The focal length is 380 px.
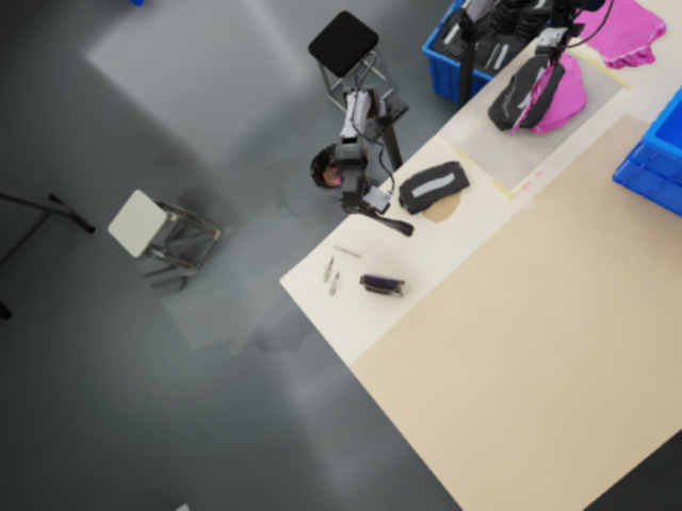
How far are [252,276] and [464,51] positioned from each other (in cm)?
167.7

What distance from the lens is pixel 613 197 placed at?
124.9 centimetres

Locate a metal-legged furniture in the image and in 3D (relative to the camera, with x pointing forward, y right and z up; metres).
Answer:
(149, 220), at (2.092, -1.065, 0.193)

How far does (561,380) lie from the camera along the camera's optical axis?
1195mm

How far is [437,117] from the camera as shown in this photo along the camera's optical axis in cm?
224.8

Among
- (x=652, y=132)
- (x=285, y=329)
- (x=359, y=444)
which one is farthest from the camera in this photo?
(x=285, y=329)

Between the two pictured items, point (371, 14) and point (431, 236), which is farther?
point (371, 14)

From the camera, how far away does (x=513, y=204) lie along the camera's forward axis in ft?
4.366

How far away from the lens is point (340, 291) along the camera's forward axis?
4.738ft

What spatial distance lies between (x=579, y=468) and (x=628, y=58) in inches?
54.11

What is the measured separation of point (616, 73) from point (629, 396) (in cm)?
108.4

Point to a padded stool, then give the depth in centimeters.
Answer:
[344, 38], 198.9 centimeters

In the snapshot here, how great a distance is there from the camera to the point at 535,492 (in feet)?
3.803

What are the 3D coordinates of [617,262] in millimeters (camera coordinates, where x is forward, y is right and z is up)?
(1212, 892, -22)

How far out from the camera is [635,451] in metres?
1.111

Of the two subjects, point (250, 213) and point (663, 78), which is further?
point (250, 213)

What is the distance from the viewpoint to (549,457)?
116.6cm

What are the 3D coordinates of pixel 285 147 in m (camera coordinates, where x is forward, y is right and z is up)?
(2.497, -0.372, 0.719)

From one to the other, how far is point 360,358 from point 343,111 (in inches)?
65.64
